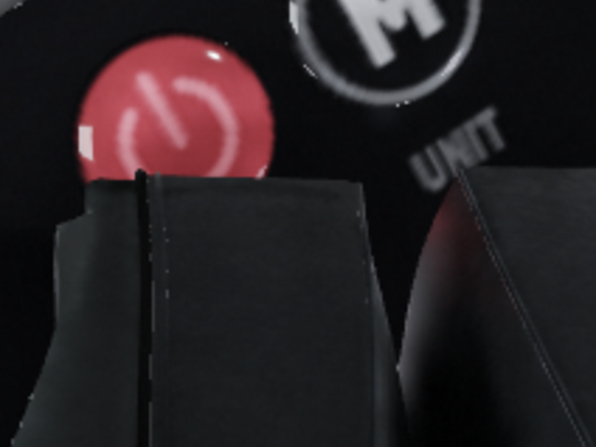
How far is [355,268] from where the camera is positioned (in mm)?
85

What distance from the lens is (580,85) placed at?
11.7 centimetres

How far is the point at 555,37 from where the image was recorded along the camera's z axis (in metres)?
0.12

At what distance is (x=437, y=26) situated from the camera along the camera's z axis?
0.370ft

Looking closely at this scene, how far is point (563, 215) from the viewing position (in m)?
0.09

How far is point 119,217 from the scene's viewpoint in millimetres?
88

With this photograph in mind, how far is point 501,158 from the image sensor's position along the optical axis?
11.7 centimetres

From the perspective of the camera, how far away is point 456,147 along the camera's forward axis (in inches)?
4.55
